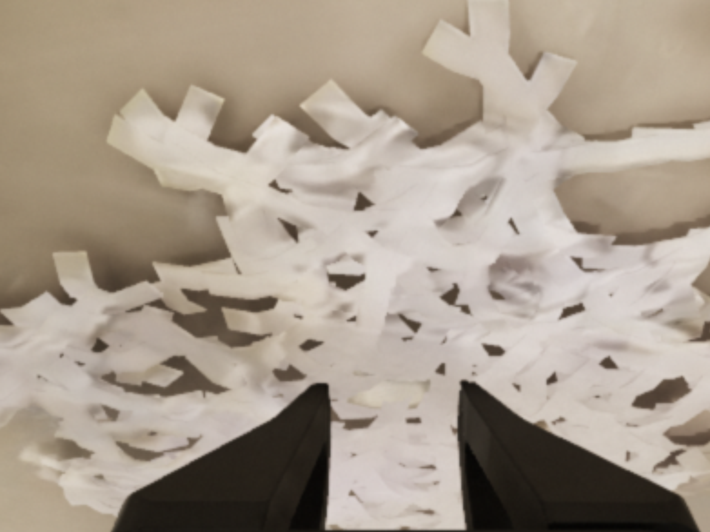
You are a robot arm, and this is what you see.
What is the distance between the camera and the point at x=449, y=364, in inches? 6.9 inches
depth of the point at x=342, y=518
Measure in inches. 8.6 inches
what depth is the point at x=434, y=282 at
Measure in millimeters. 158 millimeters
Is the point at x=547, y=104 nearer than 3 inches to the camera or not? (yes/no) No
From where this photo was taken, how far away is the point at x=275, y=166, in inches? 5.4 inches
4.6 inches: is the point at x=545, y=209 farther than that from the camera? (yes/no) Yes
